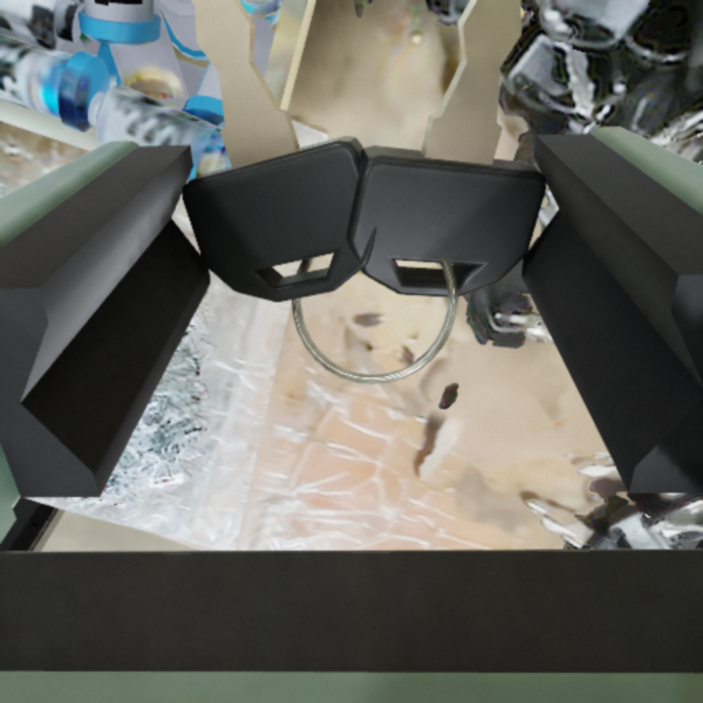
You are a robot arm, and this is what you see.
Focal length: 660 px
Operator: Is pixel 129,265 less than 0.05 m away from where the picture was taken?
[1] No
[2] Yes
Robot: 1
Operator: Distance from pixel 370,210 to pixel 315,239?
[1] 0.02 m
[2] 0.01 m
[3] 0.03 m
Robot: 2
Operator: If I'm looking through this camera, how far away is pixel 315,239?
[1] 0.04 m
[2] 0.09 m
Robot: 2
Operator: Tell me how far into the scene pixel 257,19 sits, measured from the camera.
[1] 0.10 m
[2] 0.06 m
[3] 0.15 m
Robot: 3
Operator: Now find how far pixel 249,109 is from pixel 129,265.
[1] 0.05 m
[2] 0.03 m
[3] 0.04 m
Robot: 2
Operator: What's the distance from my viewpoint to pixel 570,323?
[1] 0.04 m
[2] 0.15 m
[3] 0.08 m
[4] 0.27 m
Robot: 3
